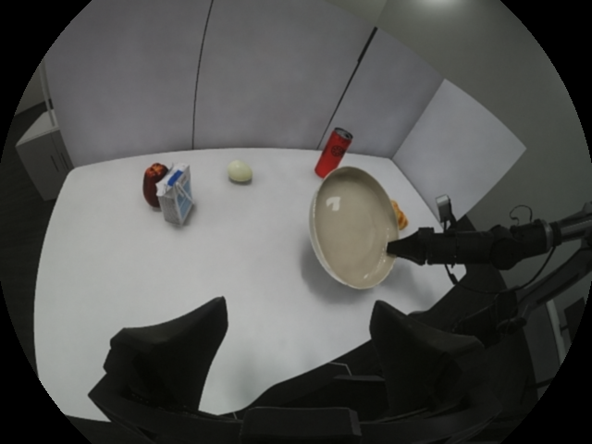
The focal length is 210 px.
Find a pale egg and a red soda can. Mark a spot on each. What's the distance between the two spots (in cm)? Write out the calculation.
Pale egg: pixel (238, 168), depth ≈ 44.6 cm
Red soda can: pixel (339, 134), depth ≈ 48.6 cm
Difference in the image plane ≈ 26.1 cm
Depth difference = 48.6 - 44.6 = 4.0 cm
Distance = √(difference in the image plane² + depth difference²) = √(26.1² + 4.0²) = 26.4 cm
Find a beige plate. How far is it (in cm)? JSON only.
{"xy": [345, 195], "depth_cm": 36.2}
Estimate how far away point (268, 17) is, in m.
0.283
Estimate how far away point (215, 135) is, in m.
0.496
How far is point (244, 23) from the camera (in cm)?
28.2
